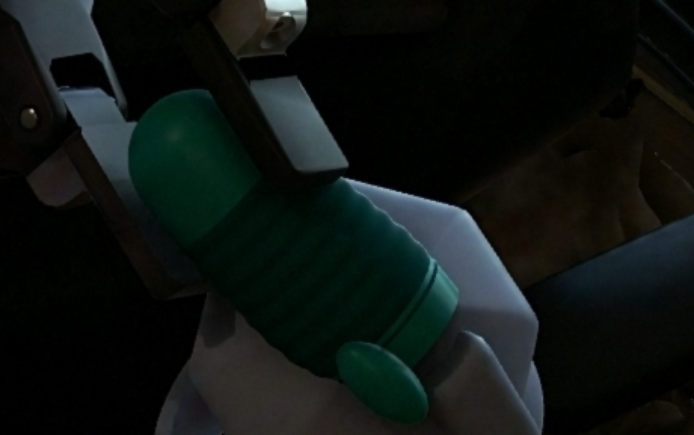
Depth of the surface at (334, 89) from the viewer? The estimated depth of the surface at (334, 89) from the camera is 35.1 inches.
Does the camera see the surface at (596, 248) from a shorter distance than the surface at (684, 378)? no
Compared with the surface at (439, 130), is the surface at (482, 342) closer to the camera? yes
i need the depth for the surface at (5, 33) Measured from the camera, the surface at (5, 33) is 23.1 inches away.
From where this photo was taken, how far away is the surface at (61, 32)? In this image, the depth of the surface at (61, 32) is roughly 23.5 inches.
